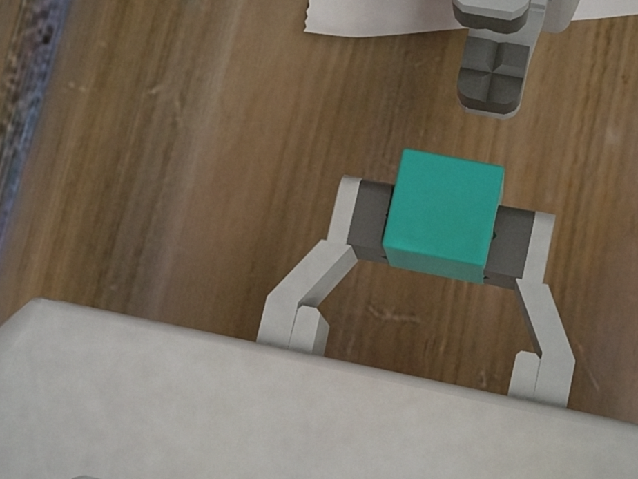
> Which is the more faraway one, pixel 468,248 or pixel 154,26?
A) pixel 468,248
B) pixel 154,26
B) pixel 154,26
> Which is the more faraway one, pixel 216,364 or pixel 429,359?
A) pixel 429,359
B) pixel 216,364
A) pixel 429,359
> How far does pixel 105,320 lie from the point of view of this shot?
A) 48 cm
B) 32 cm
B) 32 cm
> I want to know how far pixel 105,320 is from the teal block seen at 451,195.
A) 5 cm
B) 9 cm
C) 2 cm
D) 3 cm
B) 9 cm
